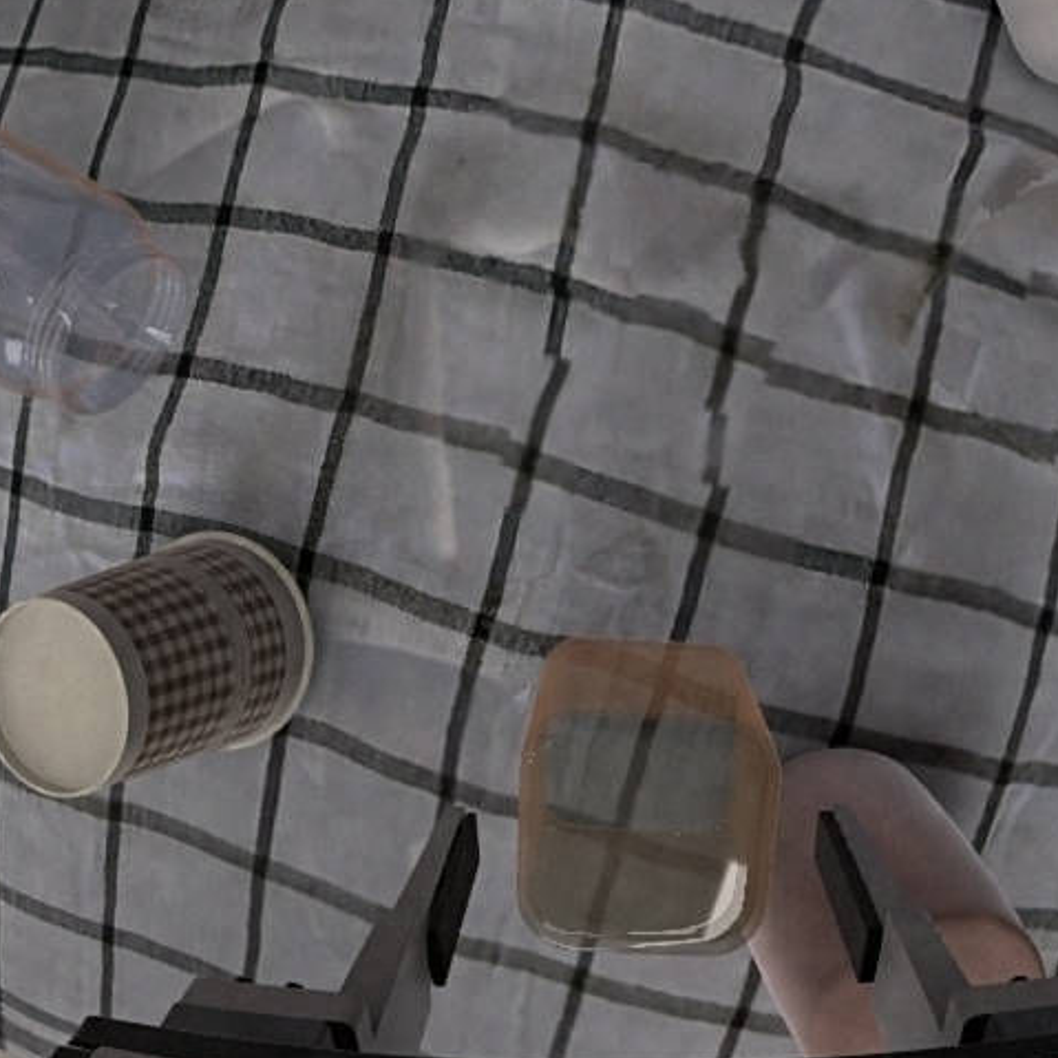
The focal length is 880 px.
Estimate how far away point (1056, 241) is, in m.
0.250
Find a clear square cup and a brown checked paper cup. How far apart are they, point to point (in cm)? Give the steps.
Clear square cup: at (615, 716), depth: about 18.3 cm
Brown checked paper cup: at (104, 712), depth: about 18.3 cm
Difference across the image: about 12.2 cm
Depth difference = 18.3 - 18.3 = 0.0 cm
Distance = sqrt(difference across the image^2 + depth difference^2) = sqrt(12.2^2 + 0.0^2) = 12.2 cm
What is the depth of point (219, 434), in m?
0.261
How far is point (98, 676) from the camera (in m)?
0.181
